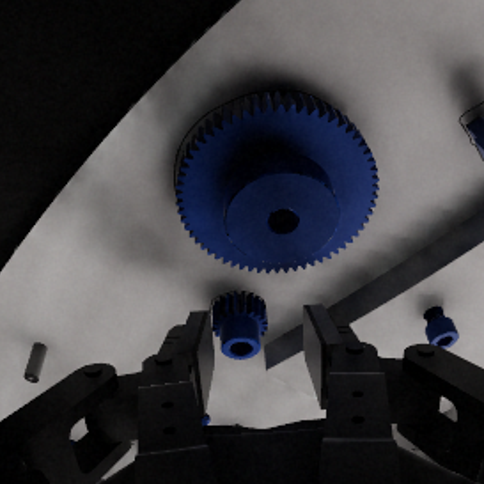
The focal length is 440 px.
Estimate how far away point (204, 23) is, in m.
0.110
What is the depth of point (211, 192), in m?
0.129
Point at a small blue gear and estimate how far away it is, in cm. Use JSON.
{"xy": [236, 335], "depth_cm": 16.0}
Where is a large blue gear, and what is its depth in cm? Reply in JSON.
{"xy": [275, 171], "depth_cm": 11.3}
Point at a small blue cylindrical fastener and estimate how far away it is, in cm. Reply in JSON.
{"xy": [438, 332], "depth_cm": 15.6}
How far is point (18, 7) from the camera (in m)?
0.100
